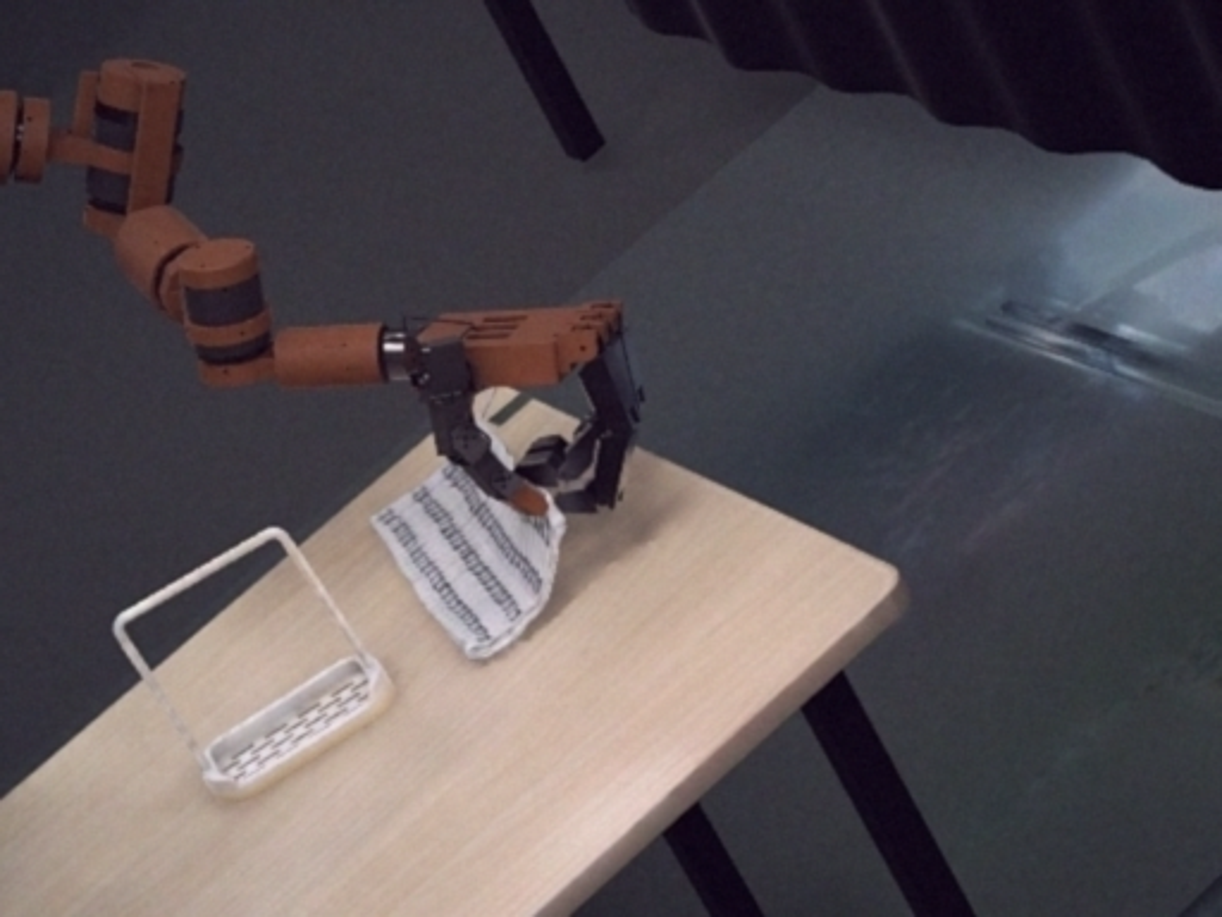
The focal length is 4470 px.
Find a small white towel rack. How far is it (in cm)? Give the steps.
Pixel: (359, 679)
Edge pixels: (169, 716), (340, 611)
Span in the image = √((340 − 169)² + (716 − 611)²) = 201 px
Real span ≈ 16.0 cm
Distance from the camera = focal length × real span / span in the image = 4470 × 16.0 / 201 = 355.8 cm
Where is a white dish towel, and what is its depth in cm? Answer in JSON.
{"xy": [490, 600], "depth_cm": 364.1}
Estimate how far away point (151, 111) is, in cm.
382.4
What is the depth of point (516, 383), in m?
3.56
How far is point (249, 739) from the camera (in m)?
3.63
